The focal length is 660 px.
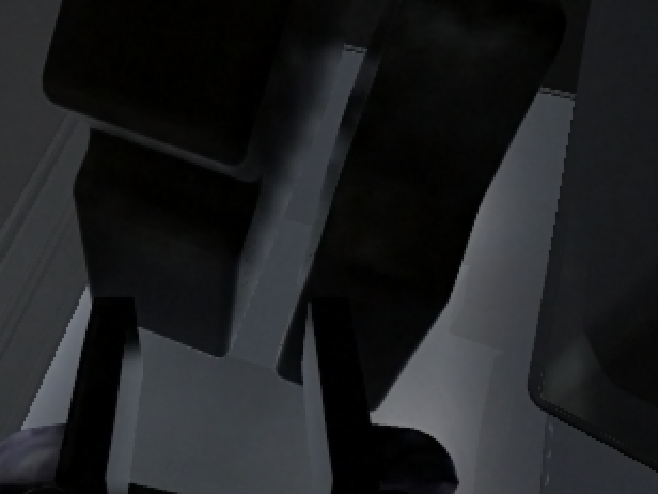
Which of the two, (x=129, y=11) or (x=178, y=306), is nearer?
(x=129, y=11)

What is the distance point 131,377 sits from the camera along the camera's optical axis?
0.116 m

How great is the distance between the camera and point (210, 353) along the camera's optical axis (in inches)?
6.88

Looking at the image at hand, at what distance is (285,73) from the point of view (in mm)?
129

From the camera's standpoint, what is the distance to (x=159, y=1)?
0.112m

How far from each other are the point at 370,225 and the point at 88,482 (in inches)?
2.94

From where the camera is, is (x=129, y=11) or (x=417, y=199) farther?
(x=417, y=199)

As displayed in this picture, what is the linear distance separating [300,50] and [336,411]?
7.4cm

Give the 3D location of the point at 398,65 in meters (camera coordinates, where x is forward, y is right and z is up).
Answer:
(0.128, 0.012, 0.034)

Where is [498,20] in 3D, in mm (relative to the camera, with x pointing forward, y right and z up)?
(122, 29, 40)

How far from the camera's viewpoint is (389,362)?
156 millimetres

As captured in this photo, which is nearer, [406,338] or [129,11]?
[129,11]

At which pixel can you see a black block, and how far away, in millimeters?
(439, 86), 128 millimeters

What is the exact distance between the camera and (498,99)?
128 mm

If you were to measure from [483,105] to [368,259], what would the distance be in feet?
0.121

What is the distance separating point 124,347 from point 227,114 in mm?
44

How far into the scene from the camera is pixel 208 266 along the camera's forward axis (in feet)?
0.473

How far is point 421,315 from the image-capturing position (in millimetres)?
142
